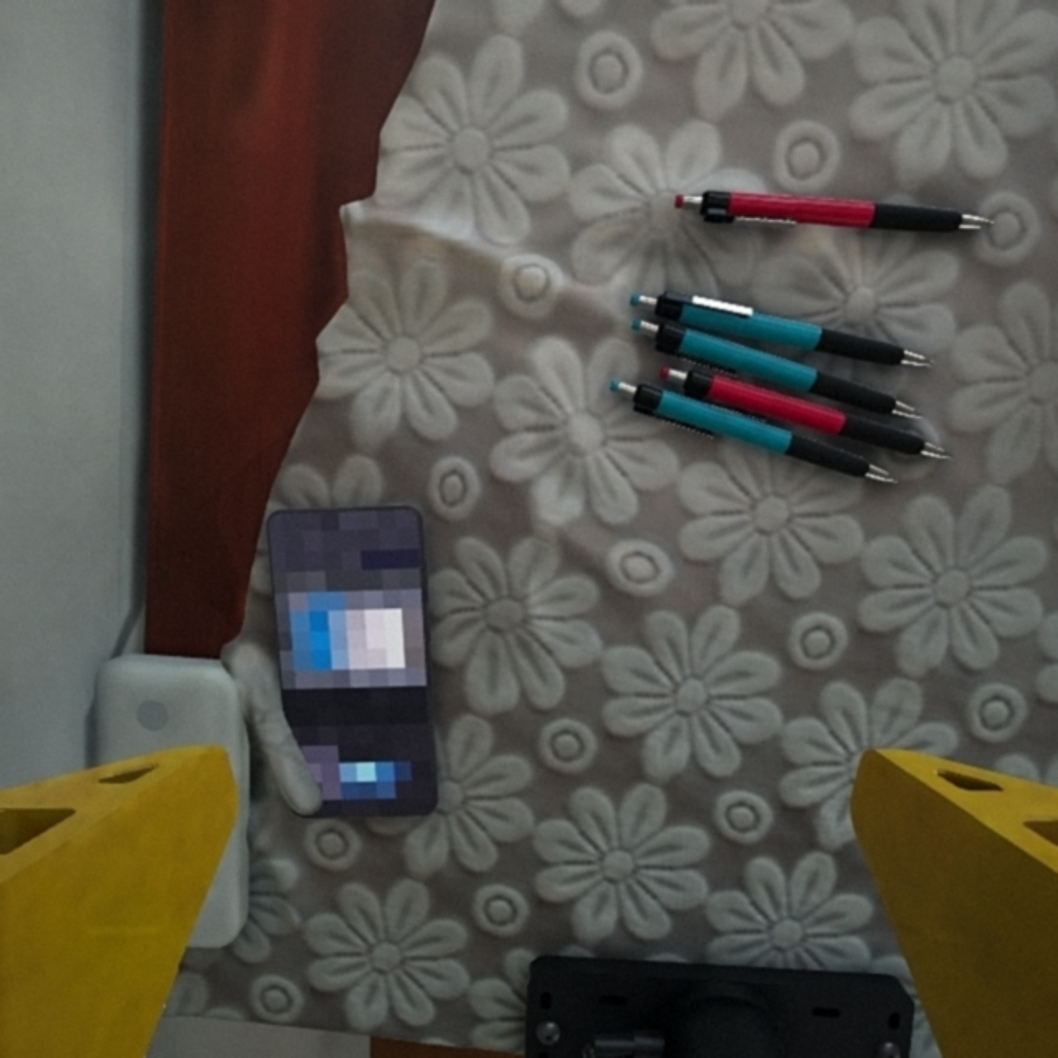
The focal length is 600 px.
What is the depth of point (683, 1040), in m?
0.293
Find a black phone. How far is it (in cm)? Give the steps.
Pixel: (367, 640)
Endpoints: (344, 507), (361, 818)
Size in pixels = sqrt((361 - 344)^2 + (818 - 507)^2) = 311 px
Physical size: about 16.1 cm
Depth = focal length * physical size / size in pixels = 600 * 16.1 / 311 = 31.1 cm
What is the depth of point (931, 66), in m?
0.267
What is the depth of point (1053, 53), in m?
0.265
